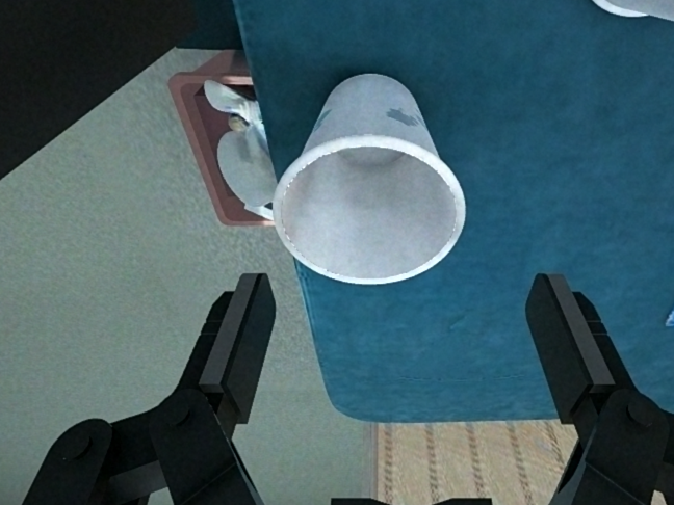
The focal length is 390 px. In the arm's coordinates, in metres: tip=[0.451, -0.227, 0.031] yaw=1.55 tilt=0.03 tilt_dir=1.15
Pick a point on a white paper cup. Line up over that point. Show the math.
White paper cup: pixel (385, 173)
Going straight down, the gripper lands at: (391, 131)
Error right in the picture: about -0.004 m
Error up in the picture: about -0.022 m
Picture right, in the arm's axes = (cos(yaw), sin(yaw)) = (cos(1.55), sin(1.55)) = (0.021, 1.000)
Picture up, in the arm's axes = (-sin(yaw), cos(yaw)) = (-1.000, 0.021)
Move = error right * picture right + error up * picture up = -0.004 * (0.021, 1.000) + (-0.022) * (-1.000, 0.021) = (0.022, -0.004) m
Goal = tip + move = (0.451, -0.227) + (0.022, -0.004) = (0.473, -0.231) m
Distance to move = sqrt(0.022^2 + (-0.004)^2) = 0.022 m
Lined up to begin with (within 0.02 m)? 0.022 >= 0.02, so no
